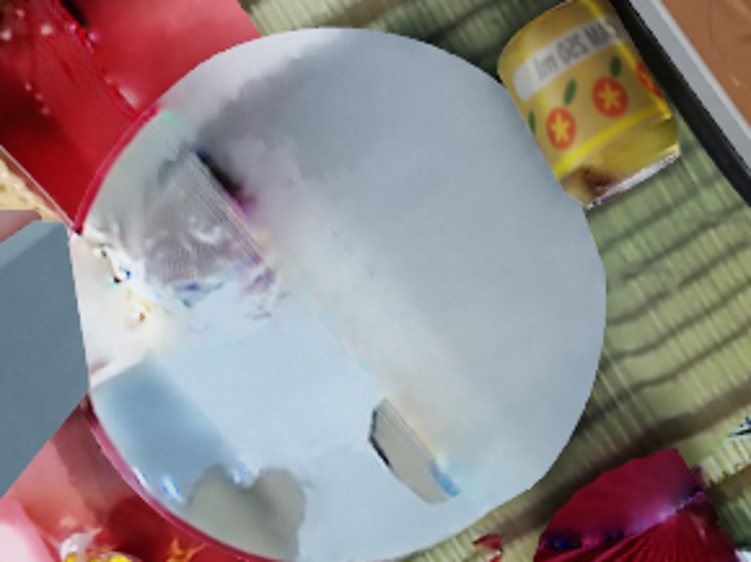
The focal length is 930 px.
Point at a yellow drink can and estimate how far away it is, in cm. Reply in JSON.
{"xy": [599, 115], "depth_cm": 44.5}
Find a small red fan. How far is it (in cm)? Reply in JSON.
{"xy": [617, 545], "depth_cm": 50.5}
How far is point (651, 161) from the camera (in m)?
0.449
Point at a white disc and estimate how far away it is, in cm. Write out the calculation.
Location: (270, 441)
Edges: (182, 78), (468, 527)
Apparent size = √((468 − 182)² + (527 − 78)²) = 532 px
Physical size ≈ 27.3 cm
Depth = focal length × physical size / apparent size = 930 × 27.3 / 532 = 47.7 cm
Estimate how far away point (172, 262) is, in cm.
45.6
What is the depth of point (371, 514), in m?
0.486
